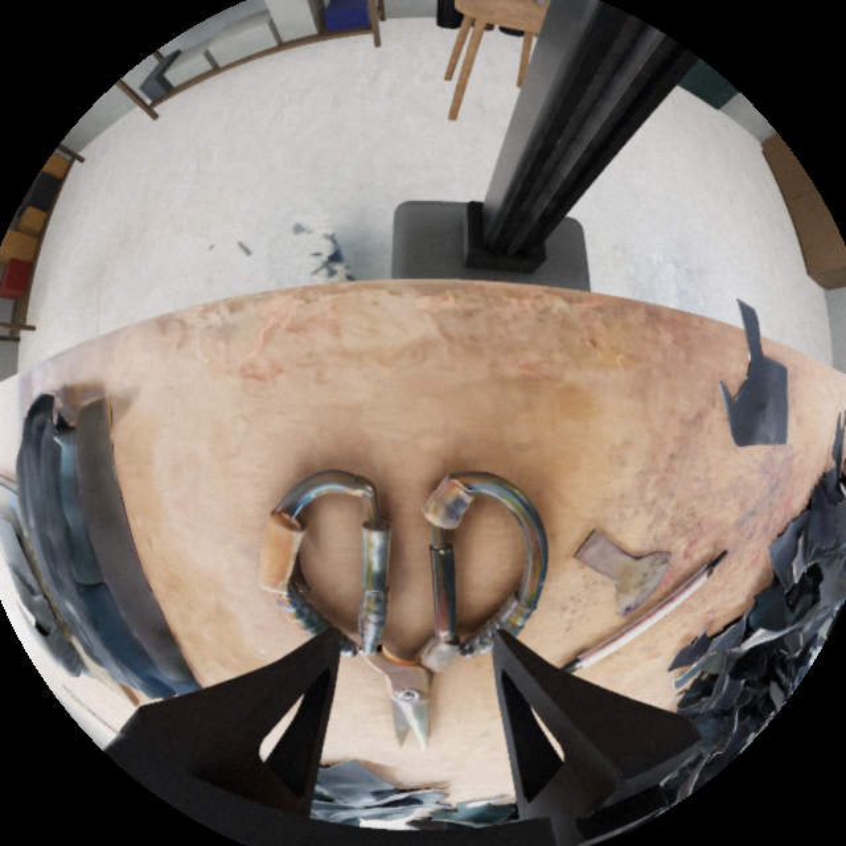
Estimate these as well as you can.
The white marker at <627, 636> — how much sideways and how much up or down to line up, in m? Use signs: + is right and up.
[0.125, -0.054]
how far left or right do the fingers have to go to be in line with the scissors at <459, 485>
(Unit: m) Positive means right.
0.016
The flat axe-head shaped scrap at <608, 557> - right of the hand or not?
yep
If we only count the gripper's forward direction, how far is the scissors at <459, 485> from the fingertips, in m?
0.029
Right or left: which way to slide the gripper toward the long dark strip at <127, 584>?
left
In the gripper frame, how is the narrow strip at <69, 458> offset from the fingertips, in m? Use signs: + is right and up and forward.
[-0.228, 0.053, 0.024]
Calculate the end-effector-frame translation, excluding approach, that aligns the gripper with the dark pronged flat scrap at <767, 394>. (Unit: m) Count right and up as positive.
[0.240, 0.094]
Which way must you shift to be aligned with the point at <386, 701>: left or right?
left
